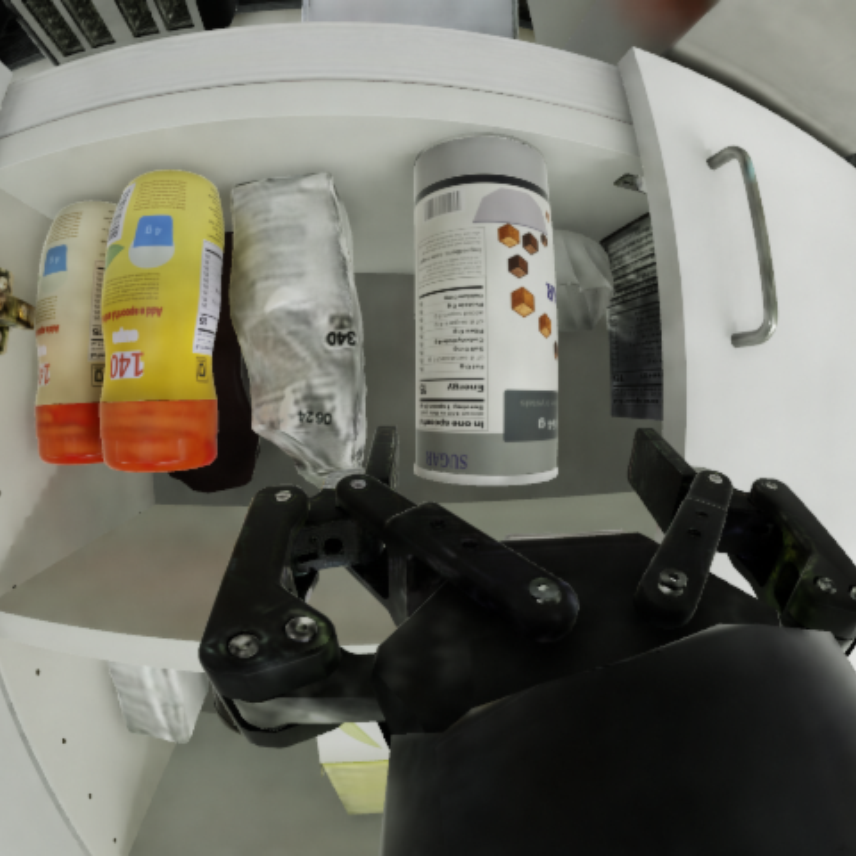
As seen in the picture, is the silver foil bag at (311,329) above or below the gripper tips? The silver foil bag at (311,329) appears above the gripper tips in the picture.
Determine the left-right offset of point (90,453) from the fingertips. About 24 cm left.
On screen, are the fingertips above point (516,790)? Yes.
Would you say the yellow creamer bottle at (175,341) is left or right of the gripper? Confirmed: left.
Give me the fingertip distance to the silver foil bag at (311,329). That's about 13 cm.
